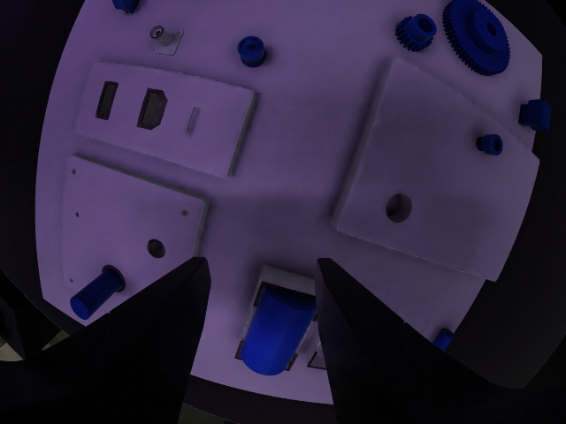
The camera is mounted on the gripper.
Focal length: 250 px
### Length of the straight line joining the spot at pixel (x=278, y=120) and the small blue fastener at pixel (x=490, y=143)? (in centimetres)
12.5 centimetres

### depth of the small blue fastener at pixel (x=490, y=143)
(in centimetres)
10.9 centimetres

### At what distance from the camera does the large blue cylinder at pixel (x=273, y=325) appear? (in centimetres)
12.9 centimetres

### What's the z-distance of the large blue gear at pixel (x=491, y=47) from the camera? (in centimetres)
10.2 centimetres

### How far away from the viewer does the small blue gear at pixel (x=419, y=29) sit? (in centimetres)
10.2 centimetres

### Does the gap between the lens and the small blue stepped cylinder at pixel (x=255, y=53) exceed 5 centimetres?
yes

